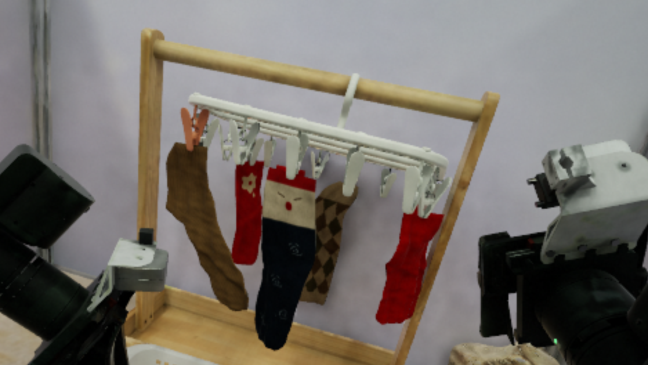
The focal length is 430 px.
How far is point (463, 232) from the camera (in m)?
0.872
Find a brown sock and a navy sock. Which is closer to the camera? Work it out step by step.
Brown sock: pixel (206, 231), depth ~ 58.5 cm
Navy sock: pixel (289, 237), depth ~ 52.7 cm
Depths: 52.7 < 58.5
Closer to the camera: navy sock
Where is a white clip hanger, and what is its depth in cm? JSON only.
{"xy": [426, 174], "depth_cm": 47.2}
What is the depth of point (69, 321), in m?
0.379
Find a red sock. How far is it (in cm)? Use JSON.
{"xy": [411, 230], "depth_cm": 59.8}
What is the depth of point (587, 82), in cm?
74.3
